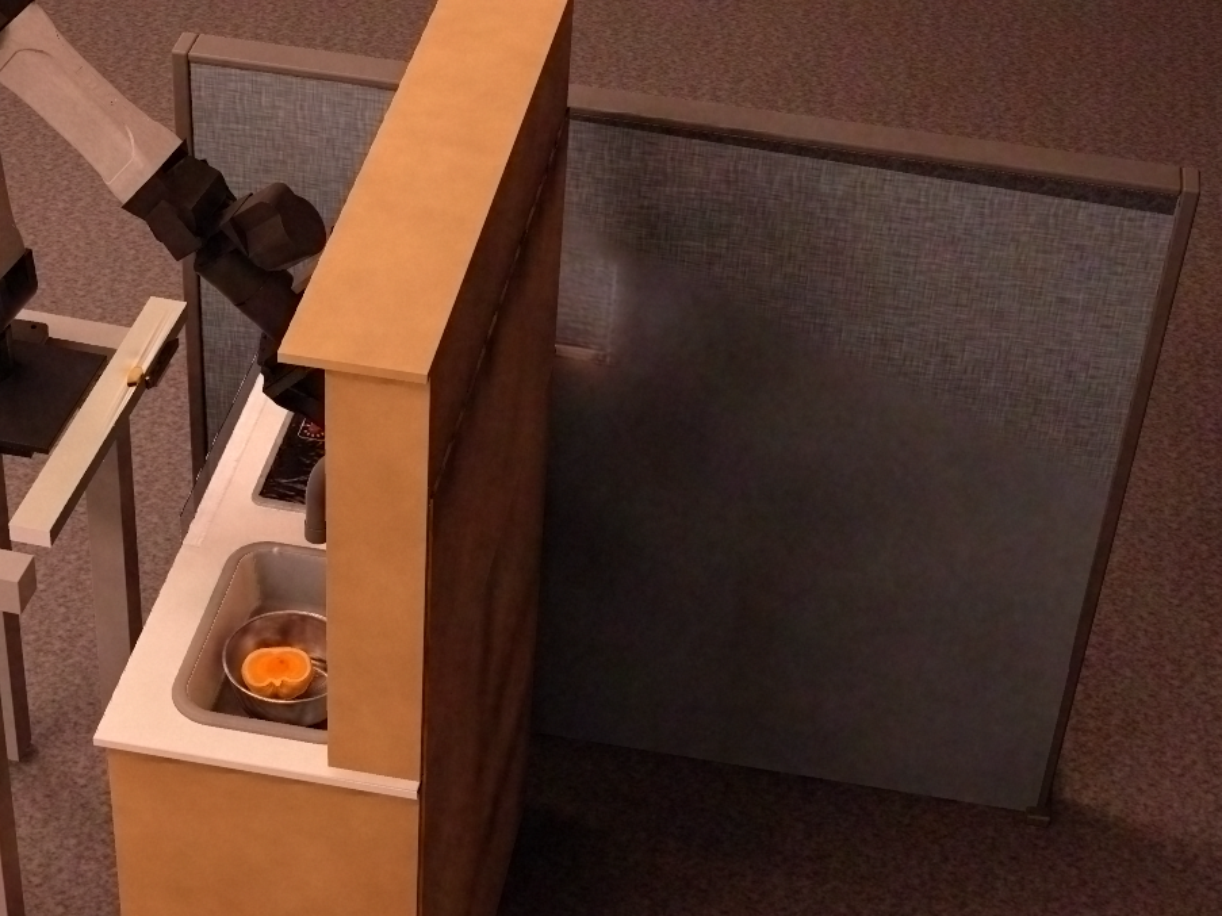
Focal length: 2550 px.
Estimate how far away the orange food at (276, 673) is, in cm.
225.9
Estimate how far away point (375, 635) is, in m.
2.04
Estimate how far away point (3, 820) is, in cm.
253.8
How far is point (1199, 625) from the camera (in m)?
3.31
